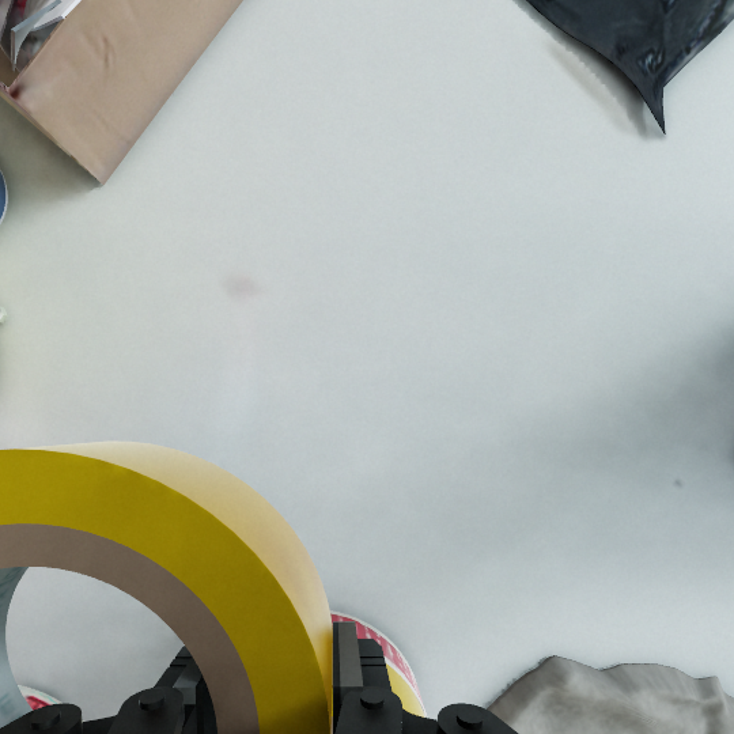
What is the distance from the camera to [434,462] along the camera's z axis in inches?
10.98

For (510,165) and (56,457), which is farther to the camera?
(510,165)

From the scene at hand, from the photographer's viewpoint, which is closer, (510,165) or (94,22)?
(94,22)

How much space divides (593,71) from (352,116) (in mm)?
136

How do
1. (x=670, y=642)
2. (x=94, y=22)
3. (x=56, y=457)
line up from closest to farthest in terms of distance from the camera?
(x=56, y=457) → (x=94, y=22) → (x=670, y=642)

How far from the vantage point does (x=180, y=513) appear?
0.088 meters

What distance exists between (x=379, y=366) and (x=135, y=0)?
0.659 ft

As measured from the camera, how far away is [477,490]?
0.278 metres

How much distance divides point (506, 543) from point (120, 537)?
9.70 inches

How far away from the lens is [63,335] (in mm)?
273

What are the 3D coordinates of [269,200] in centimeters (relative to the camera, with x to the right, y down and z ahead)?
(-6.0, -8.4, 29.4)

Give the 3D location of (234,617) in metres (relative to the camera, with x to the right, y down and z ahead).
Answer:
(-0.029, 0.055, 0.086)

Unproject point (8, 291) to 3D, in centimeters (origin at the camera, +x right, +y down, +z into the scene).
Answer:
(-21.3, -3.5, 27.5)

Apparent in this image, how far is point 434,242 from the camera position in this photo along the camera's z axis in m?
0.298

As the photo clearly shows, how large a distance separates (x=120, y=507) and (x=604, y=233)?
0.302 m

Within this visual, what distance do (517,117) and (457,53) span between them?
0.048m

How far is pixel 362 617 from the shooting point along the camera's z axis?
0.854ft

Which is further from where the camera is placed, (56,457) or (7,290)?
(7,290)

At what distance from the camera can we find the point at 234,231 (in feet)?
0.952

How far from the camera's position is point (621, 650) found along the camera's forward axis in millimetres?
270

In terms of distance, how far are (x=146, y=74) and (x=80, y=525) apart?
0.262m

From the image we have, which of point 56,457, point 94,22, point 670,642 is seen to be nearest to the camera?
point 56,457

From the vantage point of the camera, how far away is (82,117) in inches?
10.05
